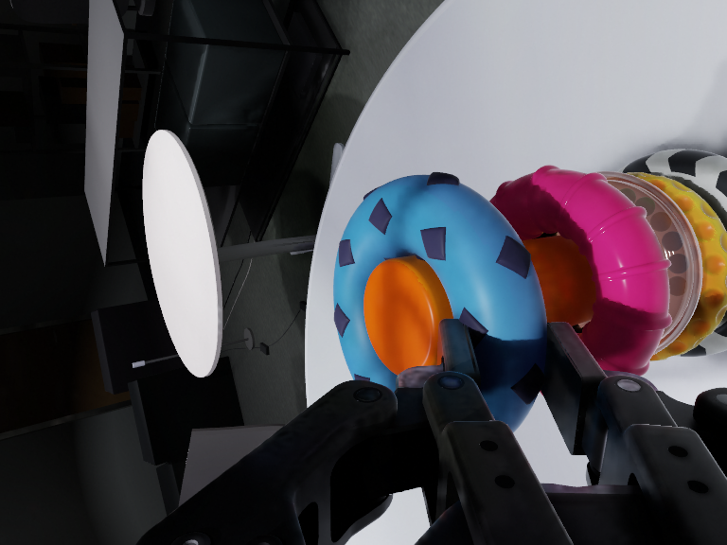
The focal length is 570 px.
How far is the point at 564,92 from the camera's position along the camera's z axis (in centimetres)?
33.9

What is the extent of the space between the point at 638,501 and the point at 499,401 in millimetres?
70

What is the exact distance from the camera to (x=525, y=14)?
1.164 feet

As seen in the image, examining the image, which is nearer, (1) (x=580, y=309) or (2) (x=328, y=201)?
(1) (x=580, y=309)

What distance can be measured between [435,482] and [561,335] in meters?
0.056

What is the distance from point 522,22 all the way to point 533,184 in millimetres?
192

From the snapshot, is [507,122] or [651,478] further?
[507,122]

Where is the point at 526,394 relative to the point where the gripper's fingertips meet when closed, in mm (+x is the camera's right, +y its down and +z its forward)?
(5, 11, -11)

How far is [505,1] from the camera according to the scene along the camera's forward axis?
36.6cm

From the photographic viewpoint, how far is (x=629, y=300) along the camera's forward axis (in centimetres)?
19.0

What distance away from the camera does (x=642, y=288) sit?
7.40 inches

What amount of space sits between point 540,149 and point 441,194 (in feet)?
0.720

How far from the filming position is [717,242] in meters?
0.221

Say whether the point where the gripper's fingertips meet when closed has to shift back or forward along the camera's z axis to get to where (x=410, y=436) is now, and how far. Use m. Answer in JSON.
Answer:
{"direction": "back", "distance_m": 0.051}

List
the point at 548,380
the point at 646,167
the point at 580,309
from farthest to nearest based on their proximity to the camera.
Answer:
the point at 646,167 > the point at 580,309 > the point at 548,380

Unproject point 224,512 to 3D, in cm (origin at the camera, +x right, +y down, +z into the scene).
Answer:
(-2.0, 3.5, 8.5)

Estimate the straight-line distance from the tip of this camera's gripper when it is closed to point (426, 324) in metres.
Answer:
0.023

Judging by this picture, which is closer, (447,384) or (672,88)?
(447,384)

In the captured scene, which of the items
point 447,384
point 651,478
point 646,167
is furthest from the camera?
point 646,167

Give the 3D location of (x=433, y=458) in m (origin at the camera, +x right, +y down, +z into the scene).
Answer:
(0.015, 0.039, 0.120)

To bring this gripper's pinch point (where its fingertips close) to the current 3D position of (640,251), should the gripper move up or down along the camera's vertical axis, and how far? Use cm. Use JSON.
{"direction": "up", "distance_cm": 3.0}

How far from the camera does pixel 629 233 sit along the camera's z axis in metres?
0.190

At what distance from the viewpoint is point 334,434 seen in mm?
105

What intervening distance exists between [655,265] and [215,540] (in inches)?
6.47

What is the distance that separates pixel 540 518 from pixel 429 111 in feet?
1.331

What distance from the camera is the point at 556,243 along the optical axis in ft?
0.716

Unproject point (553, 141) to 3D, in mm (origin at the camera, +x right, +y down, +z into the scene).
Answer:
(120, -83, 352)
